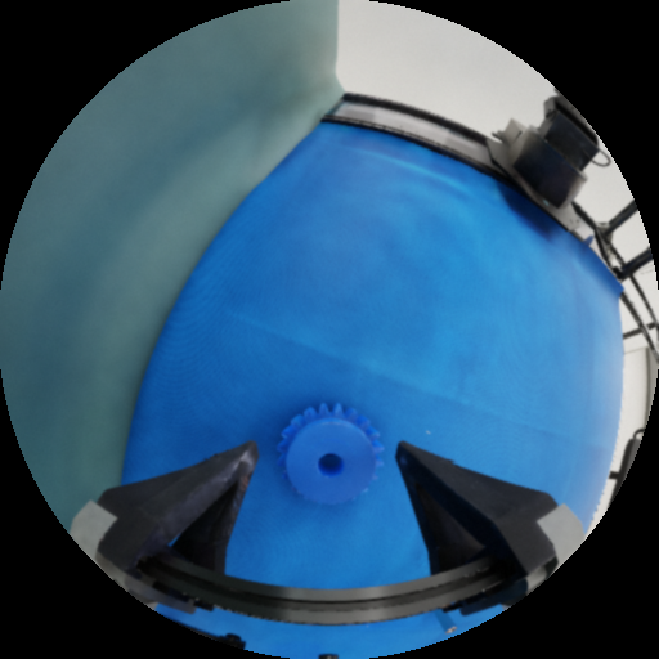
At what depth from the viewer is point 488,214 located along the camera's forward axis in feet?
0.713

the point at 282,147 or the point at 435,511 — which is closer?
the point at 435,511

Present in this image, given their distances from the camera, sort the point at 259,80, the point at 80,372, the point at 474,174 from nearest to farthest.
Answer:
the point at 80,372 → the point at 259,80 → the point at 474,174

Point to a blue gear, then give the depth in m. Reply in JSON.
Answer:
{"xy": [326, 470], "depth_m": 0.115}

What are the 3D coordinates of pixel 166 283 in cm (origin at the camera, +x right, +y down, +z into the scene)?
(-14.9, -4.2, 16.9)

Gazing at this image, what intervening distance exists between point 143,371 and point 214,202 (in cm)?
17.9

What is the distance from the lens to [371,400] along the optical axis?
6.33 inches

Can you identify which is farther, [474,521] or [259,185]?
[259,185]

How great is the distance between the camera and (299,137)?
230 millimetres

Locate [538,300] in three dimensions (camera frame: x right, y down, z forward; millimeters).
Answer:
(244, -34, 186)

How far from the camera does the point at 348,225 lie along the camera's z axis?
203mm

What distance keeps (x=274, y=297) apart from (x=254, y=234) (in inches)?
2.91

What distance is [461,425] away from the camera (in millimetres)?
154

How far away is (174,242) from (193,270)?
0.035 m

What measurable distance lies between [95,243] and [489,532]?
254mm

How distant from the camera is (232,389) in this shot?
162 millimetres

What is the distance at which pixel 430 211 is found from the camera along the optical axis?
0.212 meters

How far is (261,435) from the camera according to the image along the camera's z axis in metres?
0.153
